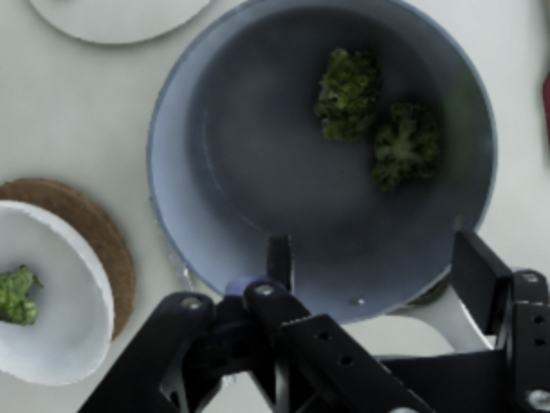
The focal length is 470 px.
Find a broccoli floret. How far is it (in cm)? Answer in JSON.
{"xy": [359, 78], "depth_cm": 30.0}
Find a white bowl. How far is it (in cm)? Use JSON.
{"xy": [40, 350], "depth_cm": 39.2}
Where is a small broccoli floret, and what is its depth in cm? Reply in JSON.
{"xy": [4, 291], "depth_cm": 34.1}
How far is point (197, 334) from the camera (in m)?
0.10
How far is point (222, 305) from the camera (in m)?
0.12
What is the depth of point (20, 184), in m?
0.37
